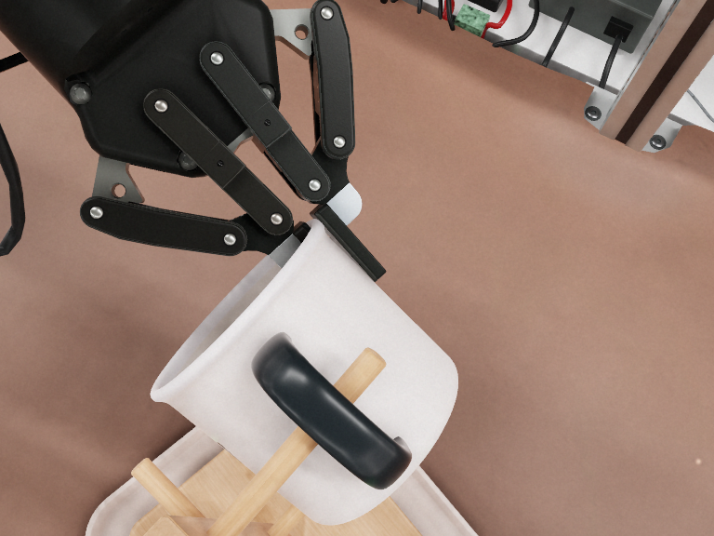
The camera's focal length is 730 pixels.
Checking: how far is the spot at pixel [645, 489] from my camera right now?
21.6 inches
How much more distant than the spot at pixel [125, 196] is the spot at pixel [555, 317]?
12.3 inches
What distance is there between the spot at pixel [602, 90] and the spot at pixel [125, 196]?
19.9 inches
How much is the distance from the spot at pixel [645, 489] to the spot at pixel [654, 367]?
3.8 inches
